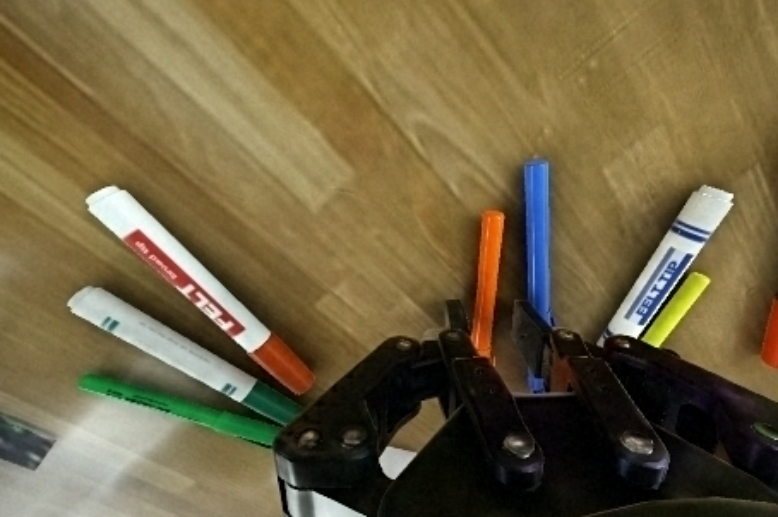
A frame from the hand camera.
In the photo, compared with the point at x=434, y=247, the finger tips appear lower.
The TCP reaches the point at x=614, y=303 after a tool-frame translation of 7cm right, 0cm up and 1cm forward.
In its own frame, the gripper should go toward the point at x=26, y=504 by 34cm left and 17cm down.
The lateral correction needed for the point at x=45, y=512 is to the left.
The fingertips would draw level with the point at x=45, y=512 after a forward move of 5cm.
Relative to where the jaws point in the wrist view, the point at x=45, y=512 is 19cm down.
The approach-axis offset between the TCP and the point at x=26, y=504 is 4cm.
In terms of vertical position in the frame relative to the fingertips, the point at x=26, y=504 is further down.
